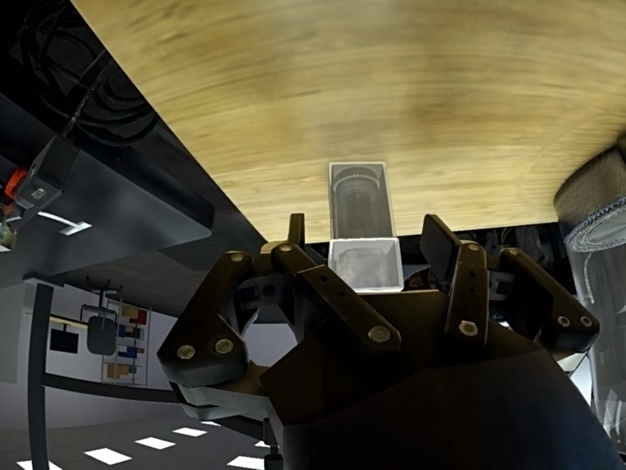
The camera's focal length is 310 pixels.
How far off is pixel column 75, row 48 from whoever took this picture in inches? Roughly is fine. 29 inches
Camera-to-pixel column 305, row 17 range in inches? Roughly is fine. 4 inches
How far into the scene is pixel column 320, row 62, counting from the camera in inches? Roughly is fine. 5 inches
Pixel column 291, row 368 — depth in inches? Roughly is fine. 3 inches
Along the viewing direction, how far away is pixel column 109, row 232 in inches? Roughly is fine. 11 inches
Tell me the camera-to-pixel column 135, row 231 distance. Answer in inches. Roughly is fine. 11 inches
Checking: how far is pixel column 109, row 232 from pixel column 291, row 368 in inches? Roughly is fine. 11 inches
